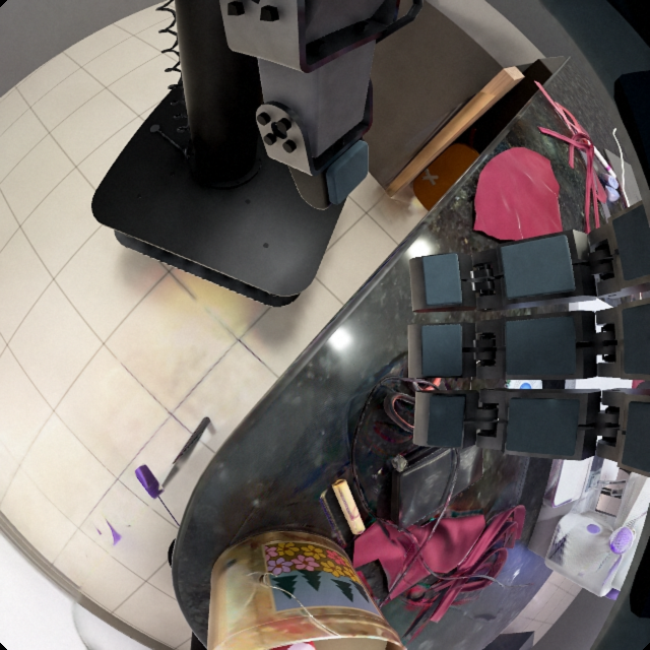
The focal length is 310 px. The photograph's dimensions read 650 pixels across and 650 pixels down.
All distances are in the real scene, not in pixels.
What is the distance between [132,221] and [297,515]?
72.1 centimetres

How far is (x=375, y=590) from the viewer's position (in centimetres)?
26.0

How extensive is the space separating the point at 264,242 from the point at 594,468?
0.77 metres

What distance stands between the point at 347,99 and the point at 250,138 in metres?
0.61

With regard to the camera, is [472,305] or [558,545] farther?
[558,545]

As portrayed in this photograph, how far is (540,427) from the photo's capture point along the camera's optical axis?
0.10m

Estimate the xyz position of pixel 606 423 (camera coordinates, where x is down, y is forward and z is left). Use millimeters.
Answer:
(38, 82, -109)

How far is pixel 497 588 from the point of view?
30.4cm

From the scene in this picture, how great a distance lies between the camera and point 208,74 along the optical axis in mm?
349

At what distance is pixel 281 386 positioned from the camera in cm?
25.9

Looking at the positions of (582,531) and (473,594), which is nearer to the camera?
(582,531)

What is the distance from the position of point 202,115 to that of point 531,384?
26.50 inches

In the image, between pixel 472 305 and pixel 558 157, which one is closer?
pixel 472 305

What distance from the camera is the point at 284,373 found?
268mm

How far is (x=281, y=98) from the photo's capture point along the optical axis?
68 millimetres

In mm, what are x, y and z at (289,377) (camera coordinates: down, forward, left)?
(44, 262, 30)

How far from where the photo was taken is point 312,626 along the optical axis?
0.12m
